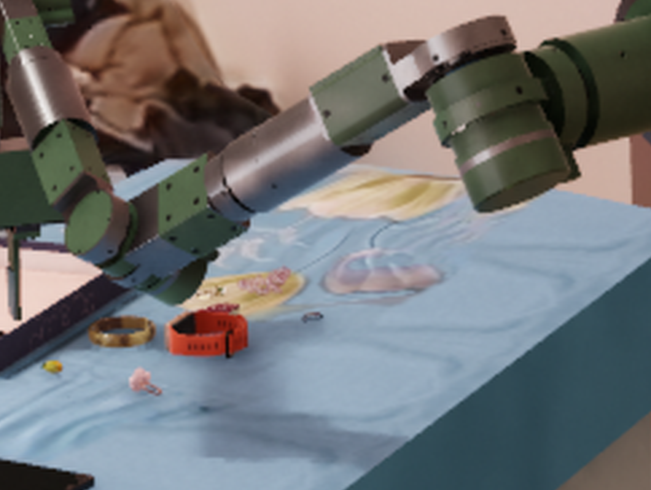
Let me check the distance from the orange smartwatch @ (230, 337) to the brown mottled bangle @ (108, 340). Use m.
0.12
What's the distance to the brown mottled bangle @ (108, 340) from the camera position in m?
4.49
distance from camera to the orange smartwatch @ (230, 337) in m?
4.44
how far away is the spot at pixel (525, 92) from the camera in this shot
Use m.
3.95
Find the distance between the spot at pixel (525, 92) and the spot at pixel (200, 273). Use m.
0.41
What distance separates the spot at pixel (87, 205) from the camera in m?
4.20
